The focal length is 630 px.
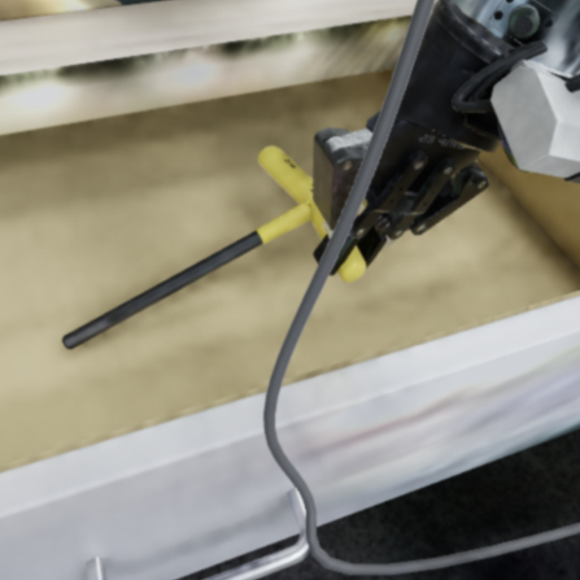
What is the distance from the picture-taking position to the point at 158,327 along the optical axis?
0.445 meters

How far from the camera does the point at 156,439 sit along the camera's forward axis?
0.859 ft

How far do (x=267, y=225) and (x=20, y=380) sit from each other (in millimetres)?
195

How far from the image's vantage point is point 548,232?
52.0 cm

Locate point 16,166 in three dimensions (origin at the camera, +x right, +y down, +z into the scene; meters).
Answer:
(-0.244, -0.110, 0.559)

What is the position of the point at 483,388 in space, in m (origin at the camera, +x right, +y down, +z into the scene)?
(0.098, 0.050, 0.317)

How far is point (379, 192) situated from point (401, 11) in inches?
5.39

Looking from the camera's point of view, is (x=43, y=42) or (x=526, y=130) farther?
(x=43, y=42)

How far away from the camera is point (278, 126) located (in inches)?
24.03

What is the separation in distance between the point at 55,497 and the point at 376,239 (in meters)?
0.252

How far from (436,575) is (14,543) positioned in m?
0.906

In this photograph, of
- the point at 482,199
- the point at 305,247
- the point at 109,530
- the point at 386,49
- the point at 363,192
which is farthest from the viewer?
the point at 482,199

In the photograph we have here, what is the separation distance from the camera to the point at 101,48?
37.4 cm

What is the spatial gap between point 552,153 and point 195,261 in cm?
30.4

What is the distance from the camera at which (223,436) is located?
0.864ft

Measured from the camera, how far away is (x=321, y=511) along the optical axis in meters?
0.363

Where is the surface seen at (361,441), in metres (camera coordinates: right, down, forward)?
(0.036, 0.075, 0.311)

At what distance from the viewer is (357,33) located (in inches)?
16.21

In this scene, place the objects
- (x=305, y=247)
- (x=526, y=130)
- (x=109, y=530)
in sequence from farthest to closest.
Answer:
1. (x=305, y=247)
2. (x=109, y=530)
3. (x=526, y=130)

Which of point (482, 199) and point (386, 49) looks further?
point (482, 199)

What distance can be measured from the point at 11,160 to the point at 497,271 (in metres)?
0.433

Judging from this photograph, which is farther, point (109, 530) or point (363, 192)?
point (109, 530)

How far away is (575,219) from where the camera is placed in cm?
48.6
